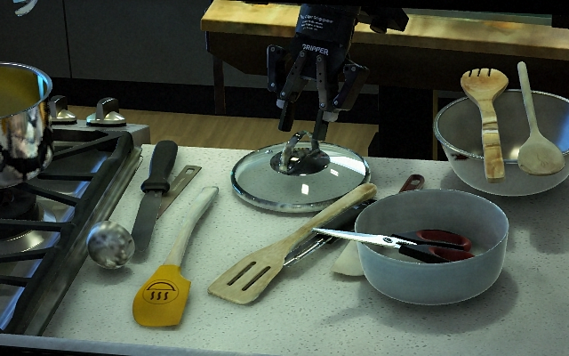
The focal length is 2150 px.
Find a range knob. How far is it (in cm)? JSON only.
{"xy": [100, 119], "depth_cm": 282.2}
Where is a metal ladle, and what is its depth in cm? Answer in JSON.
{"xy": [116, 242], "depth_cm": 250.8}
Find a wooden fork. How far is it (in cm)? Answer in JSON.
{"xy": [486, 87], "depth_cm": 273.9}
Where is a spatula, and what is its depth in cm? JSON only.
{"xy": [162, 303], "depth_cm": 245.0}
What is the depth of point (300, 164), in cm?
268.2
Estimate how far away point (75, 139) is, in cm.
277.1
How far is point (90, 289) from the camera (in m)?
2.504
